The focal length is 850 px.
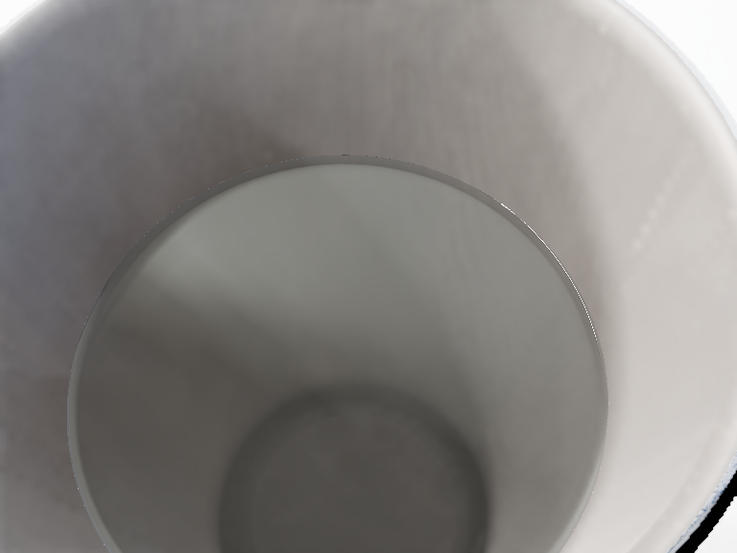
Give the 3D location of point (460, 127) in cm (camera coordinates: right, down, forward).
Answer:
(1.3, -2.2, 12.4)

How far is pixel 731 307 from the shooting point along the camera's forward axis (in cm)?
8.1

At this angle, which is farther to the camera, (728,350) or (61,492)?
(61,492)

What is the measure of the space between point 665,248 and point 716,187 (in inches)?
0.52

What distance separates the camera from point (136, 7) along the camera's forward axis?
0.103 m

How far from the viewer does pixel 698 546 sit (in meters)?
0.067

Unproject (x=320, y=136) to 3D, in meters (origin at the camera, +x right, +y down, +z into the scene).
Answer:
(-0.008, -0.022, 0.132)

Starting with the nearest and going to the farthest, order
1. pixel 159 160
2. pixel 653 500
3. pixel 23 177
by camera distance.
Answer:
pixel 653 500, pixel 23 177, pixel 159 160

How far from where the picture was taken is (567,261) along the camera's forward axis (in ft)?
0.407

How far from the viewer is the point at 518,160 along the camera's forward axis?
12.1 cm

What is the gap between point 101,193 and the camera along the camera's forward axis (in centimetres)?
11.6

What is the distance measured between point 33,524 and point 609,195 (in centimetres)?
7.7

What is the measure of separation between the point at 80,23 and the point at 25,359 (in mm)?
41

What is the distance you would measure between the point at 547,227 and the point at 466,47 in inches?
1.16

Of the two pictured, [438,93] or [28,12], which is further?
[438,93]

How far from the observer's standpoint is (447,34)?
0.111 m

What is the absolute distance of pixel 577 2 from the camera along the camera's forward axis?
97mm

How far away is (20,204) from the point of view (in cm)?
10.2

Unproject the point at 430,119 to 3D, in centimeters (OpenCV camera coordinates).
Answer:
(0.9, -2.3, 12.5)

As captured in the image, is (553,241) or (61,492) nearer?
(61,492)

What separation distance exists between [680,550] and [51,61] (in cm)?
8.3

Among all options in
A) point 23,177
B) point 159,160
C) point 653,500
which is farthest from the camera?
point 159,160
